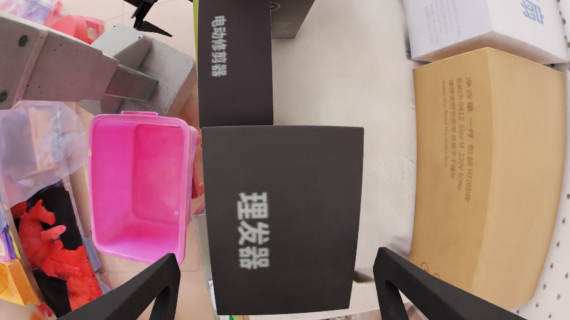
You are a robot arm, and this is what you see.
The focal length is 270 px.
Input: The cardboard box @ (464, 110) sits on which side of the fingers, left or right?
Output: right
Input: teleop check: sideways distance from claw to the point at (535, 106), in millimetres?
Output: right: 224 millimetres
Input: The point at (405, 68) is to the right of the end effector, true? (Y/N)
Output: Y
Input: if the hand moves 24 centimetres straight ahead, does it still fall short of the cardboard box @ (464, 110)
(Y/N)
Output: N
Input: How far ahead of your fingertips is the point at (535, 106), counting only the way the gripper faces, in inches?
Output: 3.0 inches
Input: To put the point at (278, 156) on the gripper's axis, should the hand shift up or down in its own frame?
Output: up
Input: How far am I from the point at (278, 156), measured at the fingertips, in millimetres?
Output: 47 millimetres
